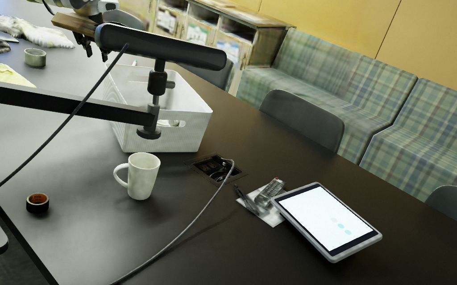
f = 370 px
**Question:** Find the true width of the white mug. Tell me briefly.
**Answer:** Approximately 10.6 centimetres.

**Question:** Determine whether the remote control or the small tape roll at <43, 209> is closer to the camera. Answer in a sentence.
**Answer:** The nearer one is the small tape roll.

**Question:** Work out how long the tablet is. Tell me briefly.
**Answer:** Roughly 26.0 centimetres at its longest.

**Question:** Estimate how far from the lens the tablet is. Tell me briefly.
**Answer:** About 107.3 centimetres.

